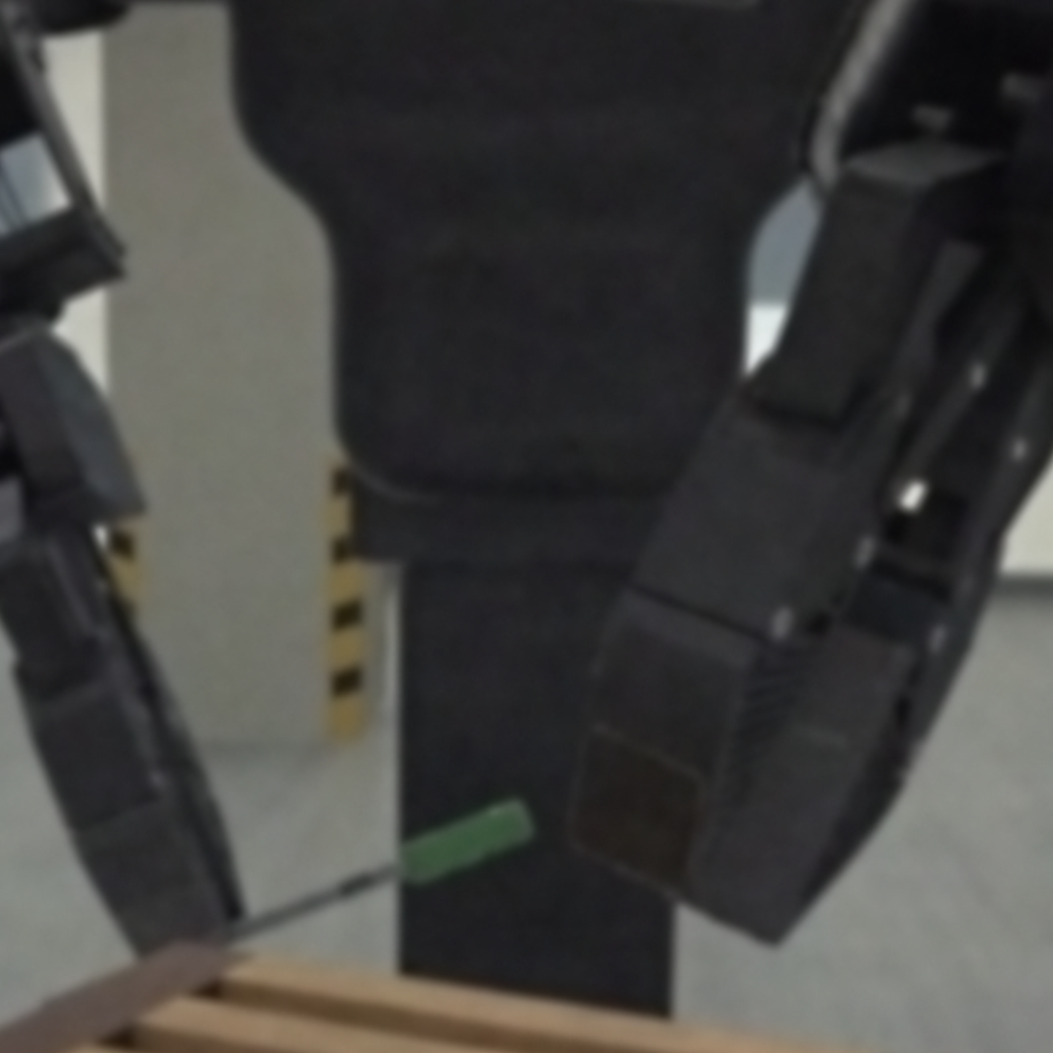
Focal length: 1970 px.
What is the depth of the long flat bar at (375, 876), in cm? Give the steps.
True span: about 8.4 cm
Edge pixels: (233, 933), (527, 817)
Span in pixels = sqrt((527 - 233)^2 + (933 - 817)^2) = 316 px
Distance from the camera = focal length * true span / span in pixels = 1970 * 8.4 / 316 = 52.4 cm
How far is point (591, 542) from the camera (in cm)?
95.3
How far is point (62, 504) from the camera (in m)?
0.517
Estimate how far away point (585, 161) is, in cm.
78.4
